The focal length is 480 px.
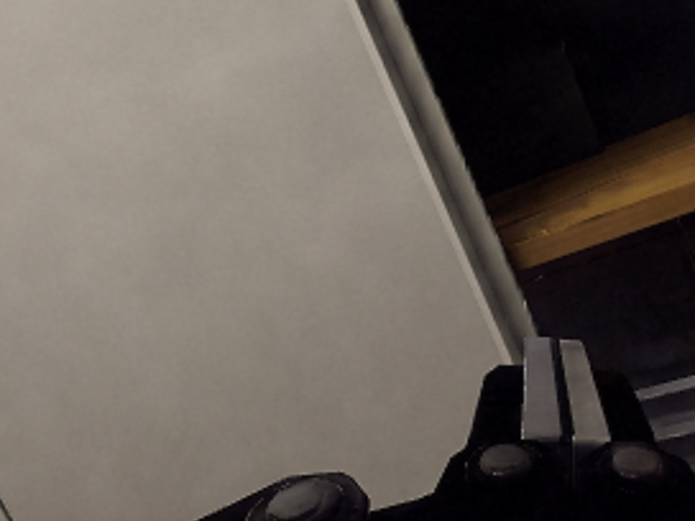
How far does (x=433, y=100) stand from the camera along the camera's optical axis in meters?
0.367

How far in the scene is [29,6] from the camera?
51.1 centimetres

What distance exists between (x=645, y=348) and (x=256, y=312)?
2.678 ft

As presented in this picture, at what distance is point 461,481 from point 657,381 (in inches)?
41.47

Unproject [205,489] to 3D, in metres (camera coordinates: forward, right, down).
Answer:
(0.603, -0.106, 0.213)

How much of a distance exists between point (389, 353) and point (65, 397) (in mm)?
365

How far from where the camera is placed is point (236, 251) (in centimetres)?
48.8

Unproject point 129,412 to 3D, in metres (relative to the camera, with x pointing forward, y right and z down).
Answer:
(0.619, -0.179, 0.136)

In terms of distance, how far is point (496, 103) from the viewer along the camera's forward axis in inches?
30.14

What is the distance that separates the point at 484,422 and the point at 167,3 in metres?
0.464

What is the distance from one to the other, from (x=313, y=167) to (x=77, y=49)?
23.3 centimetres

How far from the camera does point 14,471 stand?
2.410ft

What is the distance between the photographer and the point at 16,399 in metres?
0.693

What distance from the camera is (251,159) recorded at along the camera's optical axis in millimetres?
448

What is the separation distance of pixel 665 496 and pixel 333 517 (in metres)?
0.029

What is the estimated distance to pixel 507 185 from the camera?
804mm

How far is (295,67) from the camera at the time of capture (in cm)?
39.9

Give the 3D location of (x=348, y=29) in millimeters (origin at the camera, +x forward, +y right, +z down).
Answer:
(365, 7, -176)
